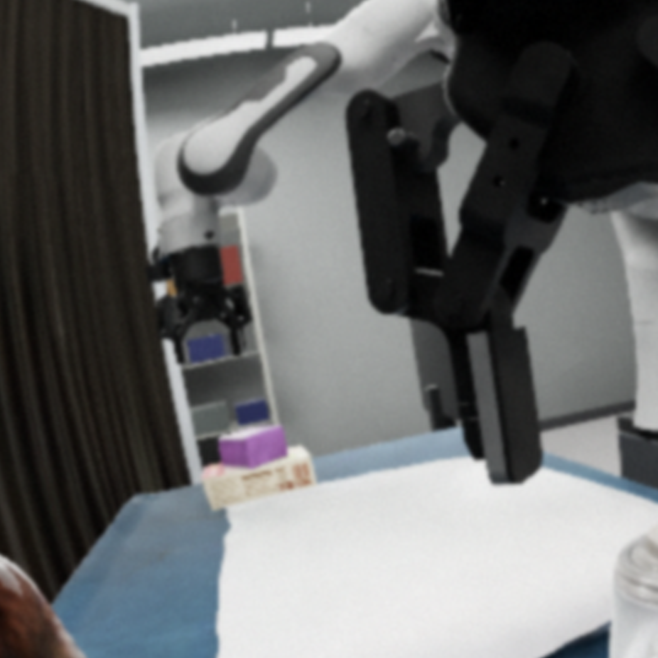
[request] The white cloth at [344, 585] vs the spot at [364, 99], which is nearer the lens?
[reply] spot at [364, 99]
[request] Quick check: how far is the spot at [364, 99] from the white cloth at [344, 585], in millimeters? Digits only.
[reply] 368
[request] 770mm — is the spot at [479, 612] closer than that to the camera?
[reply] Yes.
[request] From the camera's point of view, which is nearer: the spot at [511, 232] or the spot at [516, 516]?
[reply] spot at [511, 232]
[request] Depth difference? the spot at [536, 502] vs. the spot at [548, 585]. (in millimeters) Digits only.
[reply] 191
[request] How far into the scene is the spot at [173, 627], counting from the camera, in millimeters? Digits only.
[reply] 430
[request] What's the straight distance from the spot at [173, 627] over to the spot at [516, 516], in millimeters? Digits only.
[reply] 313
